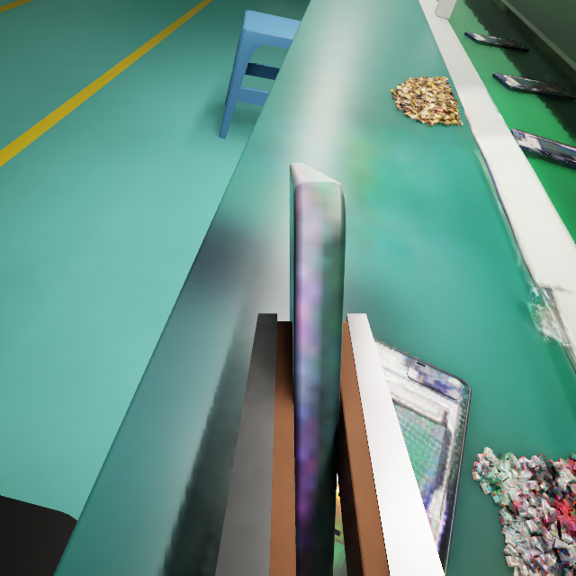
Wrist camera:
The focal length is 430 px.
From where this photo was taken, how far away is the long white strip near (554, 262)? 42.0 centimetres.
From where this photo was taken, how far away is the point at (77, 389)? 103.3 centimetres.
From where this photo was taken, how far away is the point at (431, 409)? 26.6 centimetres.
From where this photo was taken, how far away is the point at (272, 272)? 33.7 centimetres.
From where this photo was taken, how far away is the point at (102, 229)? 143.8 centimetres.
